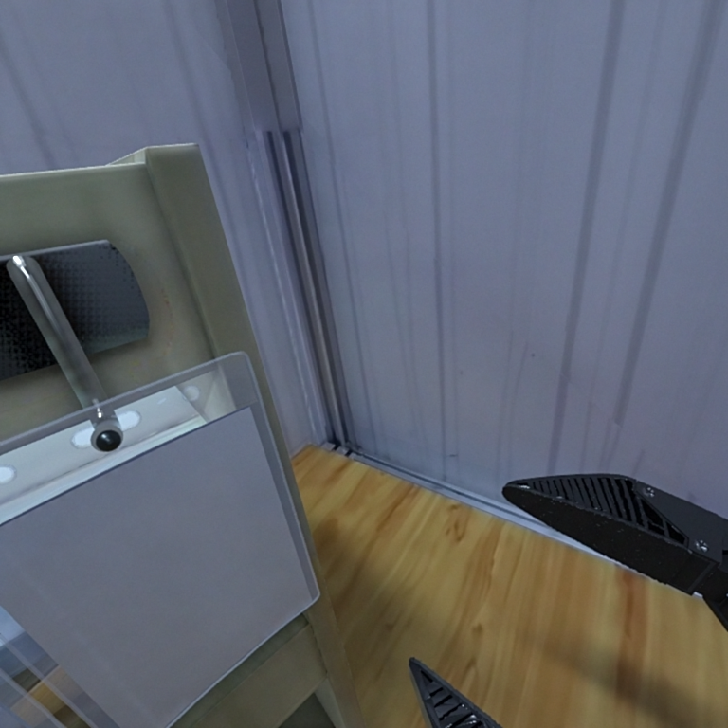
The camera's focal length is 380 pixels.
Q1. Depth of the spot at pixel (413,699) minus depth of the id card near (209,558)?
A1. ~188mm

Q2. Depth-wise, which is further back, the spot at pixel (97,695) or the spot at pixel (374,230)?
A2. the spot at pixel (374,230)

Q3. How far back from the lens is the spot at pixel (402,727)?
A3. ~293mm

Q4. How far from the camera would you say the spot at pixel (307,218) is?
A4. ~491mm

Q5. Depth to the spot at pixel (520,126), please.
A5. ~326mm

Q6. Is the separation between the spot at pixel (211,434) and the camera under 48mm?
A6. no

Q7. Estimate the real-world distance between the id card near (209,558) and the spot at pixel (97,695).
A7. ~43mm

